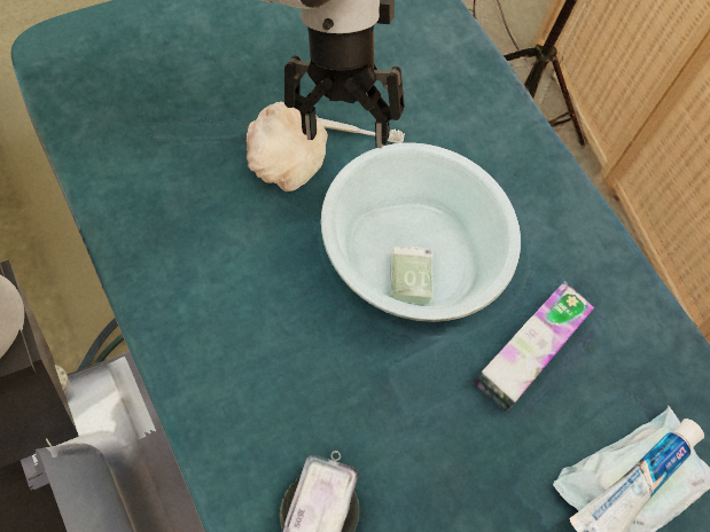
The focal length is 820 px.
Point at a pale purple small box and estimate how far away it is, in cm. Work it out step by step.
Location: (332, 479)
Edge pixels: (295, 491), (349, 509)
Apparent size = √((349 - 295)² + (509 - 491)²) = 57 px
Real size ≈ 6.2 cm
Depth = focal length · real size / apparent size = 820 · 6.2 / 57 = 89.2 cm
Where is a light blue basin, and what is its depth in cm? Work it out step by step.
Location: (387, 201)
Edge pixels: (324, 200), (517, 264)
Apparent size = √((517 - 324)² + (264 - 200)²) = 203 px
Real size ≈ 26.0 cm
Depth = focal length · real size / apparent size = 820 · 26.0 / 203 = 105.0 cm
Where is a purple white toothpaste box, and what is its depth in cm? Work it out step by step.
Location: (549, 337)
Edge pixels: (517, 331), (550, 360)
Apparent size = √((550 - 517)² + (360 - 331)²) = 44 px
Real size ≈ 5.5 cm
Depth = focal length · real size / apparent size = 820 · 5.5 / 44 = 102.5 cm
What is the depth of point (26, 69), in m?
1.152
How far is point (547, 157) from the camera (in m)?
1.267
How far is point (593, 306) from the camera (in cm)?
114.5
